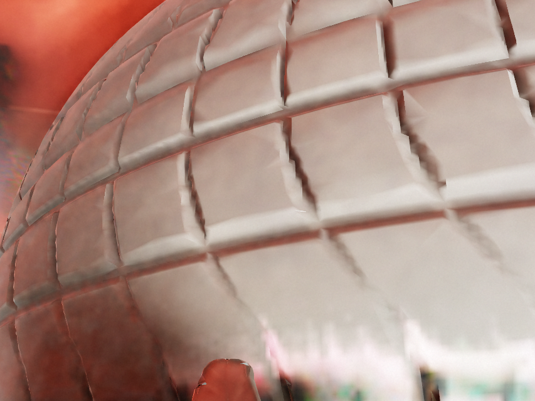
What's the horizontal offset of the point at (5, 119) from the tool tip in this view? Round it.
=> left 15 centimeters
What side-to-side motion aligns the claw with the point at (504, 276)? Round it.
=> right 6 centimeters
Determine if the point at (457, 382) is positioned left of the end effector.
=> no
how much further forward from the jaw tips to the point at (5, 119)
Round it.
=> 26 centimeters
